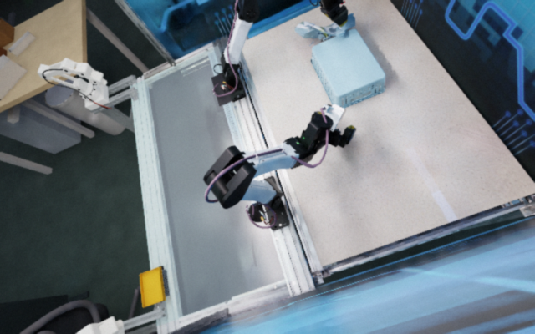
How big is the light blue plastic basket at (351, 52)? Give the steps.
Real size ≈ 29.2 cm
Opposite edges: (332, 37), (364, 100)
Apparent size = √((364 − 332)² + (100 − 37)²) = 71 px
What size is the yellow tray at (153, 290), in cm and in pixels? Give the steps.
Real size ≈ 11.5 cm
Opposite edges: (149, 270), (154, 303)
Apparent size = √((154 − 149)² + (303 − 270)²) = 33 px
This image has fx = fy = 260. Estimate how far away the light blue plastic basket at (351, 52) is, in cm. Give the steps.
Distance = focal length × real size ÷ apparent size = 260 × 29.2 ÷ 71 = 106.9 cm
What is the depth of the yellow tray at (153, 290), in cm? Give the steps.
Distance = focal length × real size ÷ apparent size = 260 × 11.5 ÷ 33 = 90.6 cm
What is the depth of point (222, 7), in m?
1.197
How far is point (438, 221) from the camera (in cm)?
81.2
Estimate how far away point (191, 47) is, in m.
1.330
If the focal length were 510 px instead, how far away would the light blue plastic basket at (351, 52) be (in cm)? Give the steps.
Distance = focal length × real size ÷ apparent size = 510 × 29.2 ÷ 71 = 209.7 cm
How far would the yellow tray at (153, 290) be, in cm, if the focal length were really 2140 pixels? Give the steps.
Distance = focal length × real size ÷ apparent size = 2140 × 11.5 ÷ 33 = 745.8 cm
